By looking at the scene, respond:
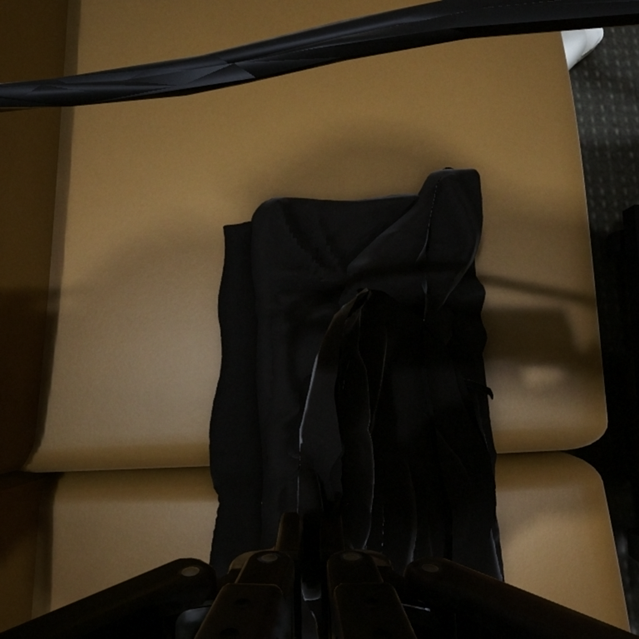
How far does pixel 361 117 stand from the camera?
0.373 metres

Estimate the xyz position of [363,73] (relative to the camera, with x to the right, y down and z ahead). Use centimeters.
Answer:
(4.0, -22.5, 37.9)

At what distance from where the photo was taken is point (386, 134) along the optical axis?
37.1cm

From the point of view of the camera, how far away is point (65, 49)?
388 millimetres

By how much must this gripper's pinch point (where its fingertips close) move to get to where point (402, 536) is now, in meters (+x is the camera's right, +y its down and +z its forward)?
(0.047, 0.037, 0.076)

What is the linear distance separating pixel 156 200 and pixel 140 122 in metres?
0.077

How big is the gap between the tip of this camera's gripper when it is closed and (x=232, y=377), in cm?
20.2

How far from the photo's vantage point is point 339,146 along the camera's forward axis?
1.207 ft

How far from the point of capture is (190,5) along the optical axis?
1.288 ft

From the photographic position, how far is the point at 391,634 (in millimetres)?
66

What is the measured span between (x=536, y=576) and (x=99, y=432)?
0.365 meters

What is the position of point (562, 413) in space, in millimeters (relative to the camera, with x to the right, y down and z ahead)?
(202, 79, 346)

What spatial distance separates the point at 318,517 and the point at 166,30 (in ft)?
1.452

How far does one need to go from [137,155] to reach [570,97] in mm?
411

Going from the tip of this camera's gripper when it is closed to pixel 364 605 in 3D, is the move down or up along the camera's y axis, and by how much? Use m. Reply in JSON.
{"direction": "up", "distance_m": 0.028}

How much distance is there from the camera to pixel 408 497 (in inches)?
9.16

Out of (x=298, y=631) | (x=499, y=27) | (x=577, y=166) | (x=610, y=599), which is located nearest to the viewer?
(x=499, y=27)

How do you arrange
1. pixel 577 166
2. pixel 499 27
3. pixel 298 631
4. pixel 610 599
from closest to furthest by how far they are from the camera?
pixel 499 27 < pixel 298 631 < pixel 610 599 < pixel 577 166

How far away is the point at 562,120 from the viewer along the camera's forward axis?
38.8 centimetres

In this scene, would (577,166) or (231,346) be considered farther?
(577,166)

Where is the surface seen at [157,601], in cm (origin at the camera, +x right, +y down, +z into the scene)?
(-3.4, 5.9, 8.7)

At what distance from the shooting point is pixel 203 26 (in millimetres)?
389

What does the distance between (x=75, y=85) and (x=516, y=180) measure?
0.374 metres

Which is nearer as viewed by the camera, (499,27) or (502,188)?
(499,27)

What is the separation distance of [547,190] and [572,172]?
0.109 ft

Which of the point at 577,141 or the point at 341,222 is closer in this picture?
the point at 341,222

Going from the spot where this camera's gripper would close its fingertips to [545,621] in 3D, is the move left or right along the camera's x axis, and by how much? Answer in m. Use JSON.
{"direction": "right", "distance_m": 0.044}
